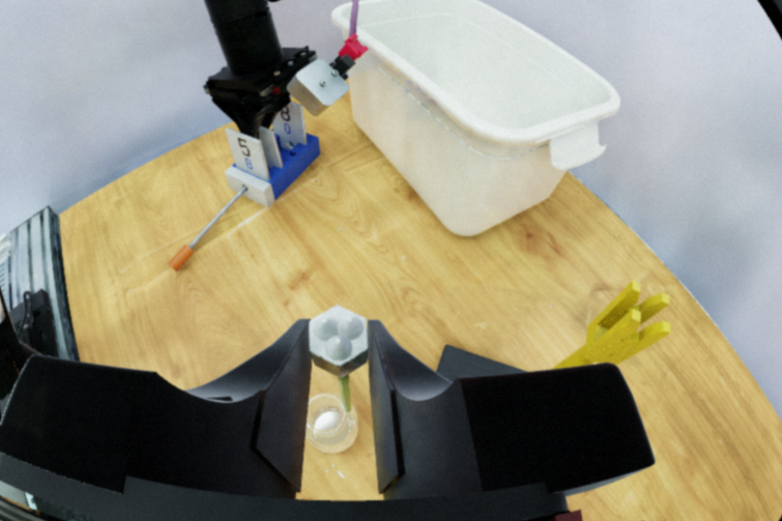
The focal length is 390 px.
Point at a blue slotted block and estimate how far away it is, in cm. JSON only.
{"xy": [267, 189], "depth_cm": 45.9}
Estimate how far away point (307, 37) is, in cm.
58.1
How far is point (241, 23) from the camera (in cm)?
29.0
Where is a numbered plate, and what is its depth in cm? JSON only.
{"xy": [257, 166], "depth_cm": 45.0}
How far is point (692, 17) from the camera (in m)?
0.254
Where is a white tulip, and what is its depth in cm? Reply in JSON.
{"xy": [343, 350], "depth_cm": 11.9}
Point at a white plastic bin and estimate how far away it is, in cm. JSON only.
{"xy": [435, 69], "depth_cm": 58.6}
